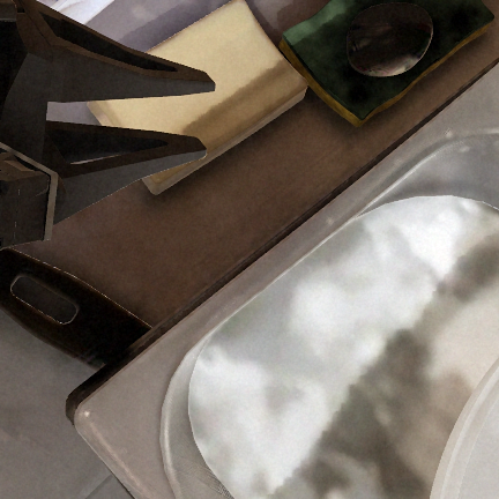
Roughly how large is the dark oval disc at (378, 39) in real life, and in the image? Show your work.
Physical size ≈ 4.5 cm
Edges: (346, 39), (430, 39)
Size in pixels = 430 − 346 = 84 px
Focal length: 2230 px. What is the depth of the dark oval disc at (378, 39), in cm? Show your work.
Depth = focal length × physical size / size in pixels = 2230 × 4.5 / 84 = 119.5 cm
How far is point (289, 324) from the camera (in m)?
1.08
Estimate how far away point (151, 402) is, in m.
0.98
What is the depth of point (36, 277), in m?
1.10
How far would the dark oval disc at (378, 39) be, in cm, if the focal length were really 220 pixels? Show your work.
Depth = focal length × physical size / size in pixels = 220 × 4.5 / 84 = 11.8 cm
